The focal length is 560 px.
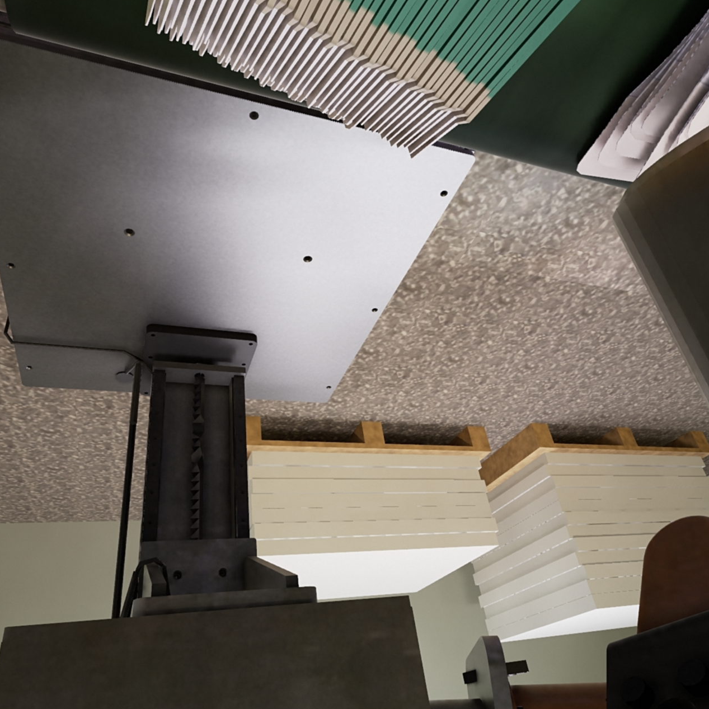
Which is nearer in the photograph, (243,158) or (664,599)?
(664,599)

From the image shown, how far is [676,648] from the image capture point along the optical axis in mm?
77

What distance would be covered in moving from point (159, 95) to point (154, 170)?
0.304 feet

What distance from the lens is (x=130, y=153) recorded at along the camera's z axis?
0.605 meters

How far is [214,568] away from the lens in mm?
688

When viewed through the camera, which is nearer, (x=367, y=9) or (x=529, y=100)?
(x=367, y=9)

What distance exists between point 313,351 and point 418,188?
36.7 cm

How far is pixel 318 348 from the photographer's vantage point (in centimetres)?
96.2

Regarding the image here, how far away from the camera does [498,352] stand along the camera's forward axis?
1818mm

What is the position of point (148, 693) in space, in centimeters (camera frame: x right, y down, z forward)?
(-15.5, 25.4, 42.0)

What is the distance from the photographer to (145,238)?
2.317ft

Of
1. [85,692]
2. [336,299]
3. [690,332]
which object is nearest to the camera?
[690,332]

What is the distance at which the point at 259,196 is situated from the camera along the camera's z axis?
67.7 centimetres

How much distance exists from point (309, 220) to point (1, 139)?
13.37 inches

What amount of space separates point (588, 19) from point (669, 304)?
18.6cm

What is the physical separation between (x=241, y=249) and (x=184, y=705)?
0.517 metres

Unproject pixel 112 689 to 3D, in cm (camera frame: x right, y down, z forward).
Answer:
(-17.9, 24.7, 41.4)

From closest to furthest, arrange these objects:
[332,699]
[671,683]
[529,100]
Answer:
[671,683]
[529,100]
[332,699]

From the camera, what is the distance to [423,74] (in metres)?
0.138

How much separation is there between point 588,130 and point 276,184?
44.8 cm

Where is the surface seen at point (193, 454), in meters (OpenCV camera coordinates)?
(-0.230, 0.143, 0.803)

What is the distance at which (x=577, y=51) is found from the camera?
24.5cm

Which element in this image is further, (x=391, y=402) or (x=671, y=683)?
(x=391, y=402)
